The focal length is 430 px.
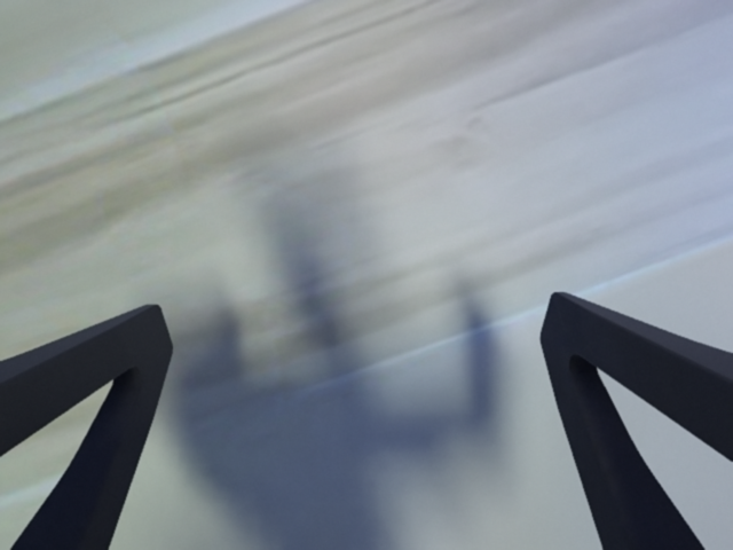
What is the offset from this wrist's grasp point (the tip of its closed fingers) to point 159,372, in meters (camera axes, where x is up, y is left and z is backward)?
(-0.012, 0.045, 0.004)

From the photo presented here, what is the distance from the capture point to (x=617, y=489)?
0.251 ft

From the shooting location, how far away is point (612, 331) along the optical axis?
0.075 m

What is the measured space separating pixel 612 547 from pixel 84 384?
0.096 m

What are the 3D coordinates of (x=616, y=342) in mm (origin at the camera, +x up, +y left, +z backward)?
(-11, -42, -73)

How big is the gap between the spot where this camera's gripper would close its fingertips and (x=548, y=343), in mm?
45

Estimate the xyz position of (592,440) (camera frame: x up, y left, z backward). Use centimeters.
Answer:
(-3.1, -4.3, -8.2)

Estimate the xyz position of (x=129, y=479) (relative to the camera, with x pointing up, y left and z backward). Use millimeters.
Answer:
(-41, 48, -88)

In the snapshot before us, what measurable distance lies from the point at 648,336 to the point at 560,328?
2.6 centimetres

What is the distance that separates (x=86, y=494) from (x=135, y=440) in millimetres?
13

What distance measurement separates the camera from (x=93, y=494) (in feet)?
0.257

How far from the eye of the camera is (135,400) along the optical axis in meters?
0.089

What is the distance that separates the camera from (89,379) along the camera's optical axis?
0.075 m

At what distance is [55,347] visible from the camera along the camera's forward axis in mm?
71

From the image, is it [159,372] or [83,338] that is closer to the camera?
[83,338]

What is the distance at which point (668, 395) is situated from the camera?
0.062 m

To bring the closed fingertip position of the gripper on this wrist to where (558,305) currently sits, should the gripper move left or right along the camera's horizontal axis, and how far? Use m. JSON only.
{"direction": "right", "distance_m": 0.045}

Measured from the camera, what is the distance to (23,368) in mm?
63

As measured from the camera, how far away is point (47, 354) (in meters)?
0.068

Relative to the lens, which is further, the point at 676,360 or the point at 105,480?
the point at 105,480
